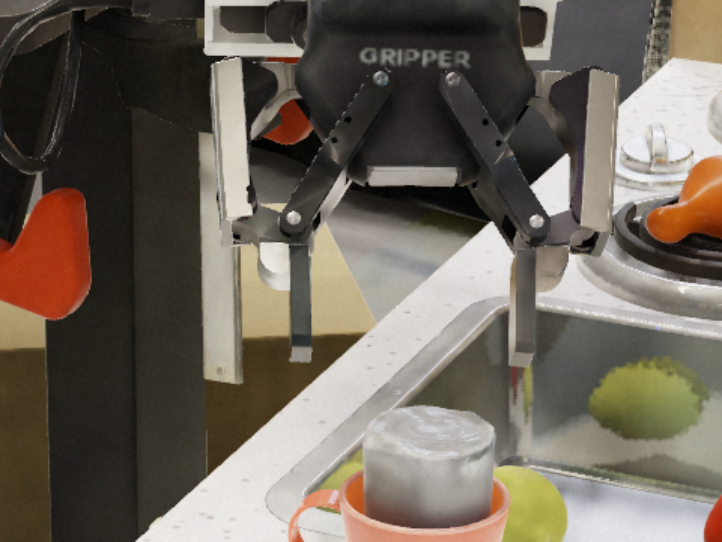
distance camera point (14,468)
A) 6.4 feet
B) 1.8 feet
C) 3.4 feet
A
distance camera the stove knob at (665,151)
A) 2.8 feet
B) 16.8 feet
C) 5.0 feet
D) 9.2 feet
C
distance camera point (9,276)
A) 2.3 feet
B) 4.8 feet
B
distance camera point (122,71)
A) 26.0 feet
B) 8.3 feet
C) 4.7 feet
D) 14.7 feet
C
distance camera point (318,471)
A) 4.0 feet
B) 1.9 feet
A
